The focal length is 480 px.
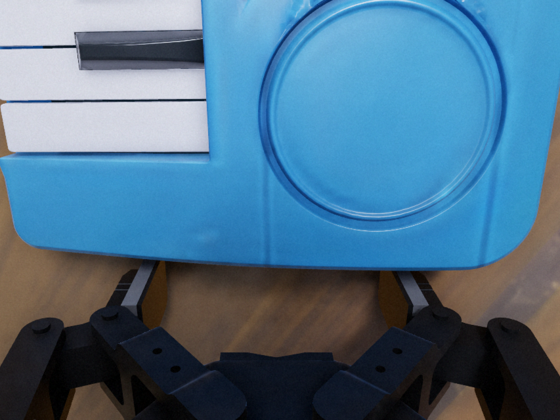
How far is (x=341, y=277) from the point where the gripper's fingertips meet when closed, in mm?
29

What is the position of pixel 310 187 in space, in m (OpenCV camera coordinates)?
(0.009, -0.007, 0.141)

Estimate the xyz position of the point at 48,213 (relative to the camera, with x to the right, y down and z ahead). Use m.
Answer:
(-0.075, 0.001, 0.154)

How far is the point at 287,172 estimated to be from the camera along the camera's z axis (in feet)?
0.46

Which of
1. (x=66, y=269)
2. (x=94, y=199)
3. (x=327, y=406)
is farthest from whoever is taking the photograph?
(x=66, y=269)

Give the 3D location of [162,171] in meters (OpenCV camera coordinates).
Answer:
(-0.035, -0.012, 0.145)

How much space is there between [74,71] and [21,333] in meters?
0.08

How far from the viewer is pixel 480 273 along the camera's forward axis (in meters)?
0.20

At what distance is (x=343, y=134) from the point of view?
13.5cm

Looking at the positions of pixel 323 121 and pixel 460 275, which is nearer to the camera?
pixel 323 121

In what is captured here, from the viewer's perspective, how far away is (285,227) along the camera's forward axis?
5.73 inches

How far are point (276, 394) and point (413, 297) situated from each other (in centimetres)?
6.3

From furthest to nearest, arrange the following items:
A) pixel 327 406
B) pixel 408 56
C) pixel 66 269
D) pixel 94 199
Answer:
pixel 66 269, pixel 94 199, pixel 408 56, pixel 327 406

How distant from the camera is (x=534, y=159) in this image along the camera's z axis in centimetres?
13.5

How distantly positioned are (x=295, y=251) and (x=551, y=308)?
129 mm

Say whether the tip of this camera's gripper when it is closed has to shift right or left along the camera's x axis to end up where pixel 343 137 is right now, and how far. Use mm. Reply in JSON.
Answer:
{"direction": "right", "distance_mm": 21}

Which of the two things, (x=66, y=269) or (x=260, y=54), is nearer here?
(x=260, y=54)

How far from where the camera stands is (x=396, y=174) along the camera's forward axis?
0.14 m

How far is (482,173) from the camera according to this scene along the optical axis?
0.447 feet

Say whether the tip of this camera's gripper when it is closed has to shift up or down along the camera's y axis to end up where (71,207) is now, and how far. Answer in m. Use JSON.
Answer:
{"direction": "up", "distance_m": 0.026}

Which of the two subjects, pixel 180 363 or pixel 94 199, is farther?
pixel 94 199

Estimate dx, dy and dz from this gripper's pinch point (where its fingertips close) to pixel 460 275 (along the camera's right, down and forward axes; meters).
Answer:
(0.078, 0.003, 0.005)

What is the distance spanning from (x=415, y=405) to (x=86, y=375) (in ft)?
0.31

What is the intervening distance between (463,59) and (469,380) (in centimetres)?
9.3

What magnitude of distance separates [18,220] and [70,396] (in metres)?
0.06

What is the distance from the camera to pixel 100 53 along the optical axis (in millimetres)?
134

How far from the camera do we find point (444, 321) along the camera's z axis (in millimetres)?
147
